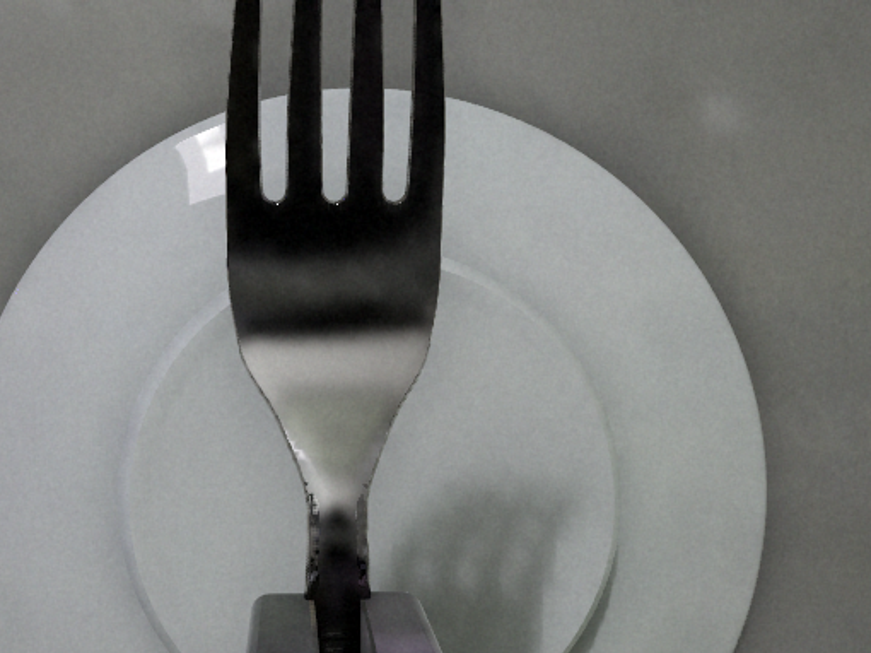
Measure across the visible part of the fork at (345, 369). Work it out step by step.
Real size ≈ 2.0 cm
Endpoints: (246, 369), (423, 369)
Apparent size = 423 - 246 = 177 px
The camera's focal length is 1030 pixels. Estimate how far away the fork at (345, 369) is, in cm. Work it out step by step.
Distance from the camera = focal length * real size / apparent size = 1030 * 2.0 / 177 = 11.6 cm
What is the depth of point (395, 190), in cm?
17.1
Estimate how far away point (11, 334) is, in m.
0.175
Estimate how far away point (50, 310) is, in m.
0.174
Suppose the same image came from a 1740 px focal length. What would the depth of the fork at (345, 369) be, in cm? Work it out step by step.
Distance from the camera = focal length * real size / apparent size = 1740 * 2.0 / 177 = 19.7 cm
